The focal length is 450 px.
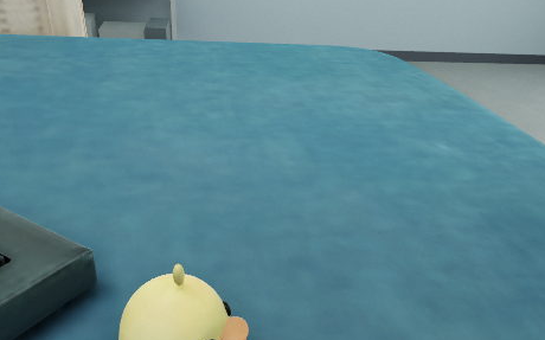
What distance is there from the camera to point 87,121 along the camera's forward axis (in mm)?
290

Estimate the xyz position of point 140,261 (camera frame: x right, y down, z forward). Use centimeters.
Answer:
(-5.0, 3.5, 17.1)

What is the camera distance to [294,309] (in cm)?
15.2

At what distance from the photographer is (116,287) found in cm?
15.7

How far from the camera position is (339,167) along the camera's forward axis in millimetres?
255

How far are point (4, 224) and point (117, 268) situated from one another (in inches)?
1.58

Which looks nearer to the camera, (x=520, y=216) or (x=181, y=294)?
(x=181, y=294)

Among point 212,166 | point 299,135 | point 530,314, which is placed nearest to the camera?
point 530,314

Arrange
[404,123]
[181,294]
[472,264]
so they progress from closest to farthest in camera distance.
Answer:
[181,294] → [472,264] → [404,123]

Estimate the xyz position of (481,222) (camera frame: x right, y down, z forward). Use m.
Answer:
(0.099, 0.025, 0.212)

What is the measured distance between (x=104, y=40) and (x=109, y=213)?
1.107 ft

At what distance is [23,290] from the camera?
12.9 cm

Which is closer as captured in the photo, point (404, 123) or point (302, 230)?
point (302, 230)

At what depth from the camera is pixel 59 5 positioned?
514 millimetres

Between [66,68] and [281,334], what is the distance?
0.330 metres

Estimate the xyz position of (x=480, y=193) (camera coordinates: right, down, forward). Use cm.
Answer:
(11.0, 1.3, 23.8)

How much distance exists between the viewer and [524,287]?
0.560 ft

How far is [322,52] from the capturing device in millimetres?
508

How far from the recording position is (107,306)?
0.489ft

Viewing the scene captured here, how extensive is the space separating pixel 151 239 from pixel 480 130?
0.247 meters

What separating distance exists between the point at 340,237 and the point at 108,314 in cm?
9.7

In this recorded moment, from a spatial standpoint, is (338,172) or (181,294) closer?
(181,294)

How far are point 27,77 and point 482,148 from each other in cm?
33.4
